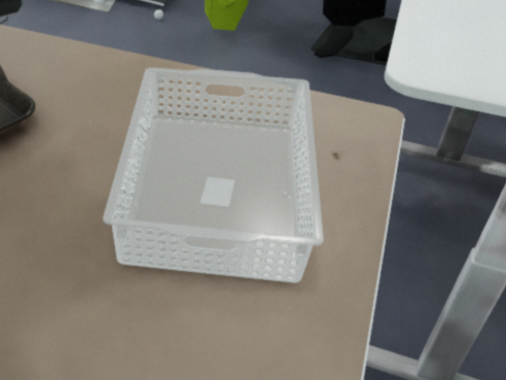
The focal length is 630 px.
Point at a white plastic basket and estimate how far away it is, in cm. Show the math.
Position in the image: (183, 212)
Endpoints: (119, 161), (318, 182)
Size in the image = √((318 − 119)² + (182 − 161)²) = 200 px
Real size ≈ 21.2 cm
Distance from the camera = focal length × real size / size in the image = 630 × 21.2 / 200 = 66.8 cm
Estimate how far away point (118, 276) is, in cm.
64.9
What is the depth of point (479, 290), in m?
1.267
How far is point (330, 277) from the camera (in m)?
0.653
